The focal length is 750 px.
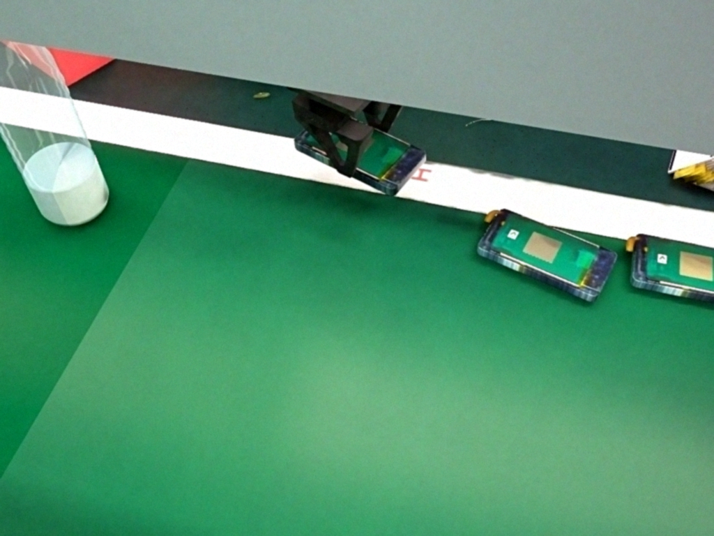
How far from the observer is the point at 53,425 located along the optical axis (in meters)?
0.582

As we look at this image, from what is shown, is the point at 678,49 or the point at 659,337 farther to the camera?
the point at 659,337

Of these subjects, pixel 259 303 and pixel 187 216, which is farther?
pixel 187 216

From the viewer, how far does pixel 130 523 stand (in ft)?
1.752

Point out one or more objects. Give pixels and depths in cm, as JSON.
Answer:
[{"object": "green circuit board", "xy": [526, 252], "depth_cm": 65.9}]

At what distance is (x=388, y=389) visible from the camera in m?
0.595

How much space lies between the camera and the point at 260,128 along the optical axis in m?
0.789

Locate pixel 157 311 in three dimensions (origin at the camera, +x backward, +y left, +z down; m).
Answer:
(-0.647, 0.172, 0.037)

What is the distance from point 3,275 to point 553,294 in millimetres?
488

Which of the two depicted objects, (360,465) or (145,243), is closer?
(360,465)

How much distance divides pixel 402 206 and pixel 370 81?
347 millimetres

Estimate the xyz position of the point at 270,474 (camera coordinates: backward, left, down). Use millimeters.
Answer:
(-554, 64, 152)

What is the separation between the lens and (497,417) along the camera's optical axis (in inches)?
22.78

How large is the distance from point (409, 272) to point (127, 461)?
28.0 centimetres

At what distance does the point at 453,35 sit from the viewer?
0.340m

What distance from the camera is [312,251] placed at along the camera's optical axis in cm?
68.4

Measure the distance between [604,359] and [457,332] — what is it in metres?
0.120

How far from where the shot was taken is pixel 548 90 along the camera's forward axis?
0.349 meters
